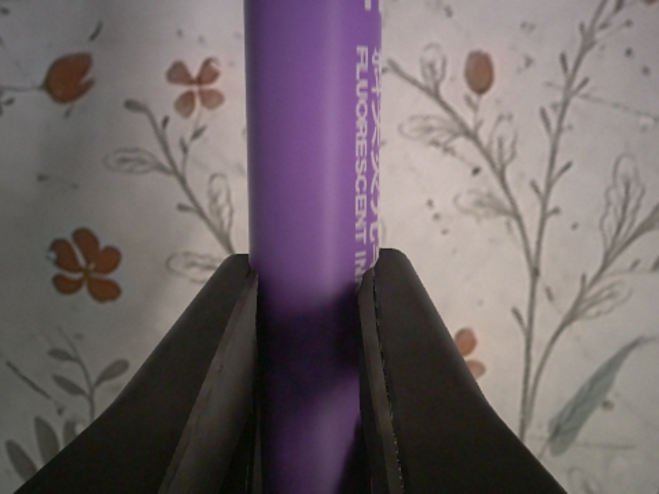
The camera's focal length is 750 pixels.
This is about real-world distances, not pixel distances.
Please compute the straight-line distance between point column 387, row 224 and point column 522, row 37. 4.4 cm
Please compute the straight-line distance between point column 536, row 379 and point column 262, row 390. 8.6 cm
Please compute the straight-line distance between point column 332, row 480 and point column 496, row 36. 9.3 cm
